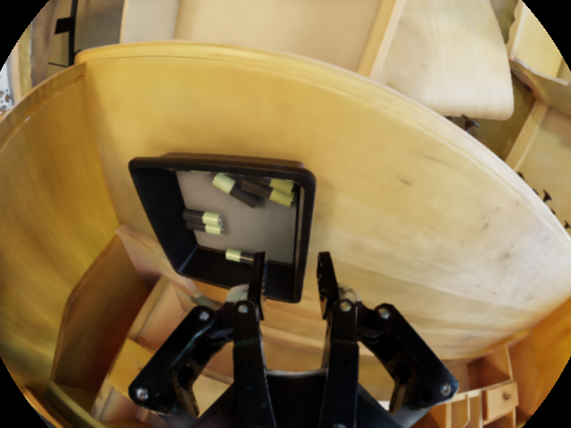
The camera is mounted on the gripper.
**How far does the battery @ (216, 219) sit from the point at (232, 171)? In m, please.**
0.099m

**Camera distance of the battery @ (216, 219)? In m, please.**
0.233m

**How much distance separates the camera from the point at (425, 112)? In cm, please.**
13.7cm

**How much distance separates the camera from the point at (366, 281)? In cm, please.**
27.2cm

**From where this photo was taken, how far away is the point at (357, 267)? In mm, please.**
257mm

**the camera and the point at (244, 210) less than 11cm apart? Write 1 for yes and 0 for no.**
0

